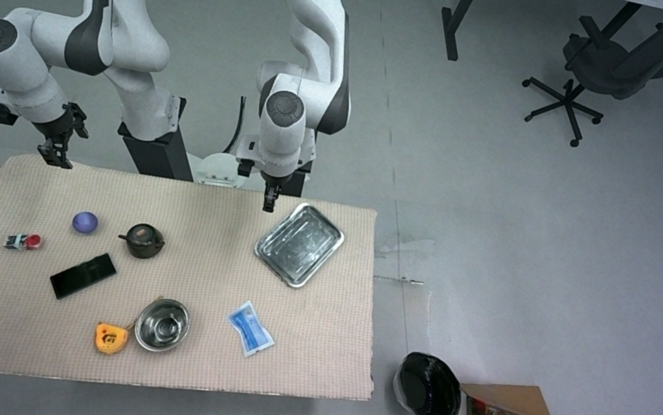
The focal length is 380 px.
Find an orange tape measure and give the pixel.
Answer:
[114,342]

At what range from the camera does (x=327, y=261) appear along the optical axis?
1242 mm

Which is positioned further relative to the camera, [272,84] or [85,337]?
[85,337]

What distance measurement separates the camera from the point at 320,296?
3.890ft

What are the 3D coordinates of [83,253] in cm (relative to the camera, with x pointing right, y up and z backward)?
(-72.3, -13.5, -111.8)

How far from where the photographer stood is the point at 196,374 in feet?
3.374

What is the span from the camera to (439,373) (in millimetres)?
1692

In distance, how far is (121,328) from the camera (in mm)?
1047

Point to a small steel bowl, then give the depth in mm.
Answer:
(159, 319), 1071 mm

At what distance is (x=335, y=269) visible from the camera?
1234 millimetres

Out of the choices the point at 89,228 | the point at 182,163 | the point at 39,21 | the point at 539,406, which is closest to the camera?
the point at 39,21

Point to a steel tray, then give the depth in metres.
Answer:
[294,246], 1.243 metres

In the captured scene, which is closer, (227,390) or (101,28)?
(101,28)

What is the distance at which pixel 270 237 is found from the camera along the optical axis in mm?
1231

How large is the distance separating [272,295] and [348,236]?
1.049 ft

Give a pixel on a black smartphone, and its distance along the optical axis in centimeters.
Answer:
[80, 273], 108.4 centimeters

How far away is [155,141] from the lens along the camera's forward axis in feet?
4.342

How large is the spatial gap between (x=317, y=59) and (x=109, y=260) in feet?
2.704

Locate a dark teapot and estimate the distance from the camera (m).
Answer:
(155, 246), 1.122 m

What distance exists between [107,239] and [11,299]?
0.270m

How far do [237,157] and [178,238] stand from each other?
0.518m

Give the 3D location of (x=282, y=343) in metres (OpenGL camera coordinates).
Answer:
(-0.141, -0.392, -1.102)

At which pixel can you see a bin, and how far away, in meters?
[413,380], 1.822 meters
